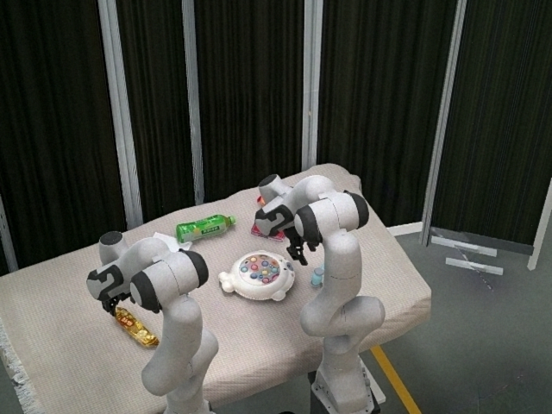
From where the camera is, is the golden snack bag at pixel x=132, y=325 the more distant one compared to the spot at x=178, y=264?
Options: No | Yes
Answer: Yes
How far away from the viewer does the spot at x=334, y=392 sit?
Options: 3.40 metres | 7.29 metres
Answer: 3.40 metres
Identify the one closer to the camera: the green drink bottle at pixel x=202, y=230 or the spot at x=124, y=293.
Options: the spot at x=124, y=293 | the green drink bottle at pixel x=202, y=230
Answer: the spot at x=124, y=293
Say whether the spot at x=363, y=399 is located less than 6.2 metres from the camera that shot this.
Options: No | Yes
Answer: Yes
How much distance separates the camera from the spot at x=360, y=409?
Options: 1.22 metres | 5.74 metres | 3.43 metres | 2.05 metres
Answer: 3.43 metres
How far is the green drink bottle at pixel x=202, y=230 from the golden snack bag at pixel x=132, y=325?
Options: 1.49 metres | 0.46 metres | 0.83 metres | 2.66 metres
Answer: 0.46 metres
